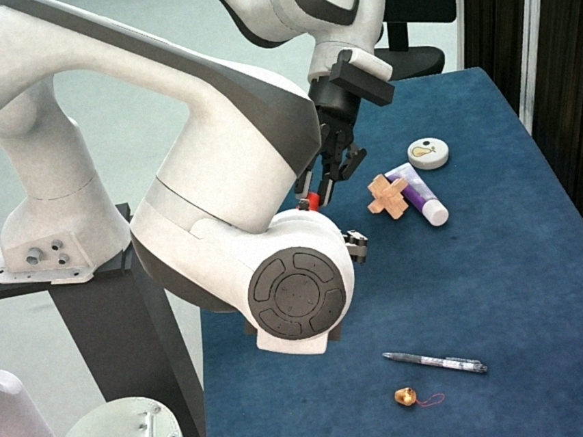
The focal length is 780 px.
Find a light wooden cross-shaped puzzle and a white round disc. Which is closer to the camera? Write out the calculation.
Light wooden cross-shaped puzzle: at (391, 195), depth ≈ 124.1 cm
White round disc: at (435, 154), depth ≈ 137.3 cm
Compare the depths: 124.1 < 137.3
Closer: light wooden cross-shaped puzzle
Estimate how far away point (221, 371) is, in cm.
108.1
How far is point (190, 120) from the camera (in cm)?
58.4
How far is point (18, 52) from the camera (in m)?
0.496
